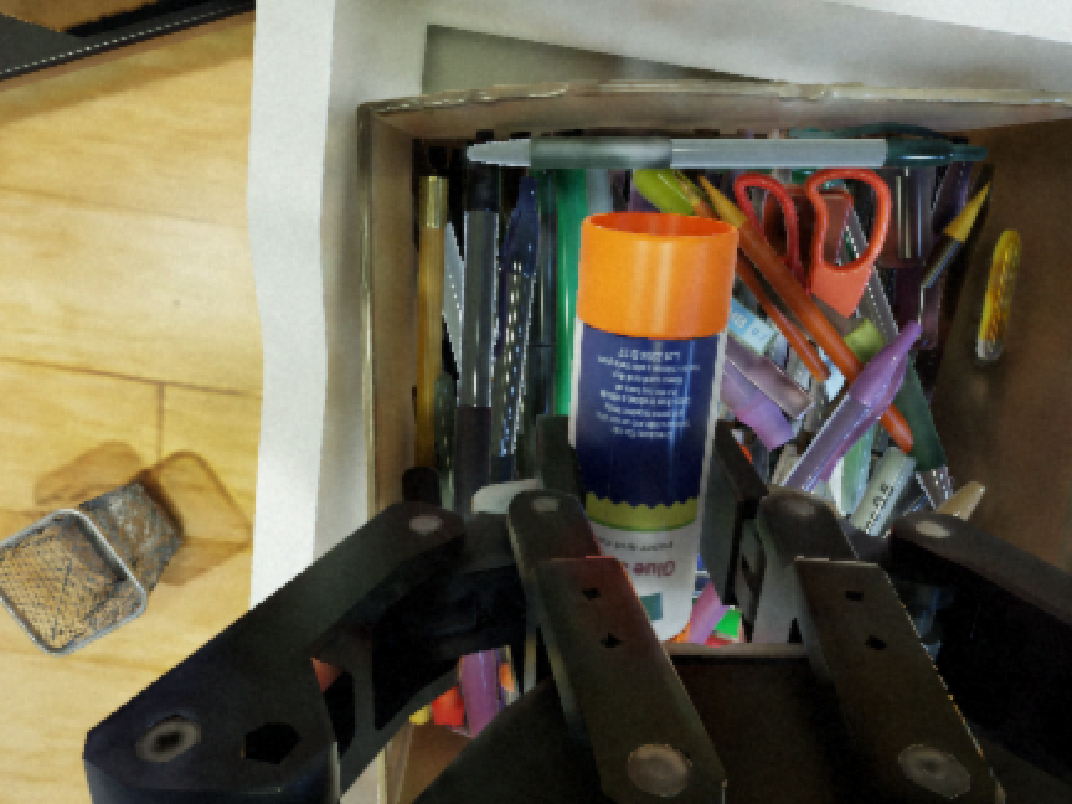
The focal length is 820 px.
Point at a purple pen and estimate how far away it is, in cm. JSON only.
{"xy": [889, 375], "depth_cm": 24.8}
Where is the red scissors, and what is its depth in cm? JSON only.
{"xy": [837, 279], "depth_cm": 25.5}
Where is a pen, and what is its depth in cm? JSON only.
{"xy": [601, 150], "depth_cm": 22.2}
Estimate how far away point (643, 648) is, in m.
0.09
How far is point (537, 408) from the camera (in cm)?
27.1
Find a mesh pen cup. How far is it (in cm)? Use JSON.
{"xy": [140, 527], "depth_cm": 65.4}
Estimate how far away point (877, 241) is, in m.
0.25
